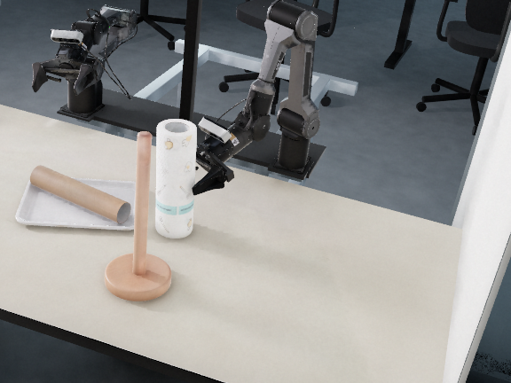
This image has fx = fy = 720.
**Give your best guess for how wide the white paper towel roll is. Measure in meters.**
0.08 metres

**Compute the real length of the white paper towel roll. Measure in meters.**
0.26 metres

